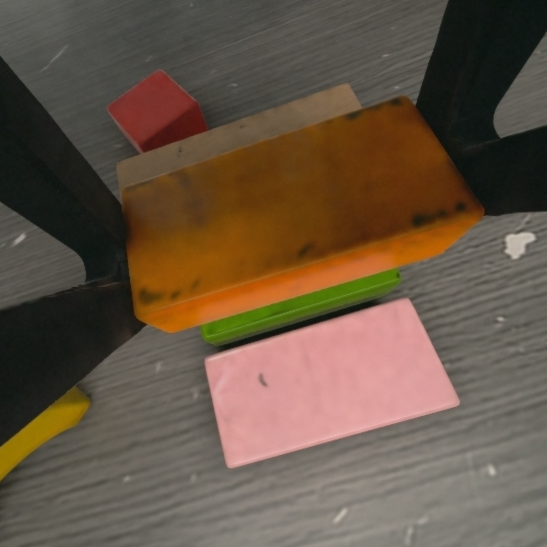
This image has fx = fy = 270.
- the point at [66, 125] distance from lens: 13.4 cm
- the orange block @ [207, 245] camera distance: 4.5 cm
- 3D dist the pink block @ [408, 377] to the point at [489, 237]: 6.1 cm
